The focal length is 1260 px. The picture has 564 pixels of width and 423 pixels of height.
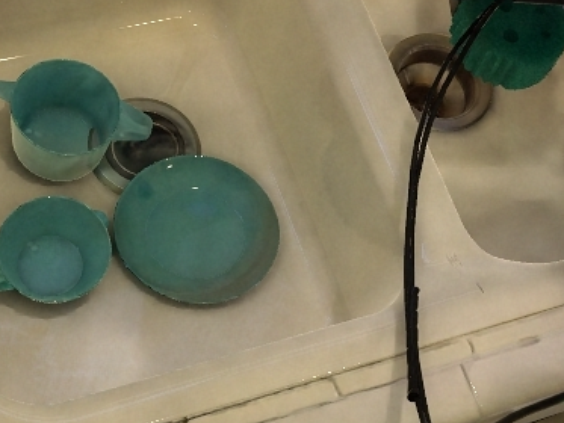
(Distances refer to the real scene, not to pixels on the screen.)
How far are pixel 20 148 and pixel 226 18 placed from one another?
0.253m

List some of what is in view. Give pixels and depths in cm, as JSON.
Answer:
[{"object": "teal container", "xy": [61, 242], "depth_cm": 110.6}, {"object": "teal dish", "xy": [230, 236], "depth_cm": 114.5}]

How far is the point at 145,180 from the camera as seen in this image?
114.4 cm

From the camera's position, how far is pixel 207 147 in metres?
1.185

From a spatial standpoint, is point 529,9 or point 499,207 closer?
point 529,9

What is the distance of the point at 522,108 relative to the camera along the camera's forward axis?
1.283 m

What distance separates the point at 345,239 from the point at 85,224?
0.228m

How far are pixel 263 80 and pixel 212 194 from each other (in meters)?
0.119

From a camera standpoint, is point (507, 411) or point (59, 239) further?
point (59, 239)

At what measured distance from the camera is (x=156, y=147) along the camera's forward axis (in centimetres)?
117.3

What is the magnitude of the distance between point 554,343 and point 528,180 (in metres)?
0.328

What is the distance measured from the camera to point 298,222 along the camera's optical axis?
1159 mm

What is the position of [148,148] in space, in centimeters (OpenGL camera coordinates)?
(-12.4, 5.8, -117.1)

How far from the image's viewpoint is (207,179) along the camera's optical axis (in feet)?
3.816

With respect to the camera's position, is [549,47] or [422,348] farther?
[549,47]

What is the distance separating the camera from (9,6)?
1.136m

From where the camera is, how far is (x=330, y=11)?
1.064 meters

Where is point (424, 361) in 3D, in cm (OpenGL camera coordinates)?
(10.4, -11.0, -91.5)
